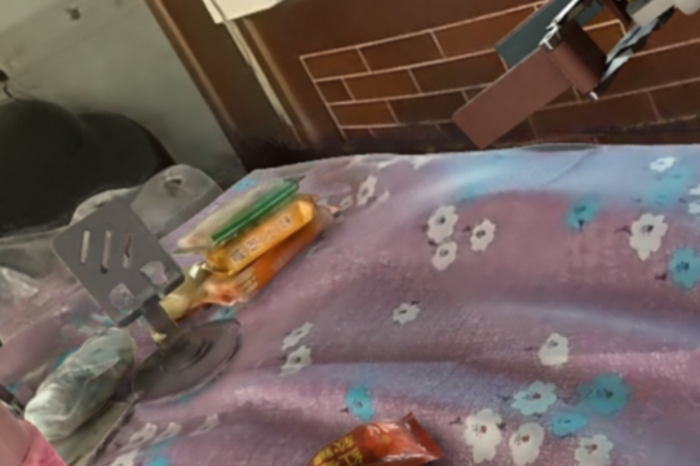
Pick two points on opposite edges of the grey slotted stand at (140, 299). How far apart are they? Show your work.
True size ≈ 14.4 cm
Endpoints: (85, 216), (198, 385)
Size in pixels = √((198 − 85)² + (385 − 216)²) = 203 px
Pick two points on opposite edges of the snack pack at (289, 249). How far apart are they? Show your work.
True size ≈ 11.8 cm
Endpoints: (208, 302), (334, 220)
Size in pixels = √((334 − 208)² + (302 − 220)²) = 150 px
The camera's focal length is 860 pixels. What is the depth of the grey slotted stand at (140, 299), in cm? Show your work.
Distance = focal length × true size / size in pixels = 860 × 14.4 / 203 = 61.0 cm
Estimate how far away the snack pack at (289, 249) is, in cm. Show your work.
Distance = focal length × true size / size in pixels = 860 × 11.8 / 150 = 67.7 cm
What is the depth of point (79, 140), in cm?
167.7
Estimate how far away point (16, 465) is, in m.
0.360
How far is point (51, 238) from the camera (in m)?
1.258
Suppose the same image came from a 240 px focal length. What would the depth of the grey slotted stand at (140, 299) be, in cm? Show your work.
Distance = focal length × true size / size in pixels = 240 × 14.4 / 203 = 17.0 cm
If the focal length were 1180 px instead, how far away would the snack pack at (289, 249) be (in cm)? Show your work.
Distance = focal length × true size / size in pixels = 1180 × 11.8 / 150 = 92.8 cm
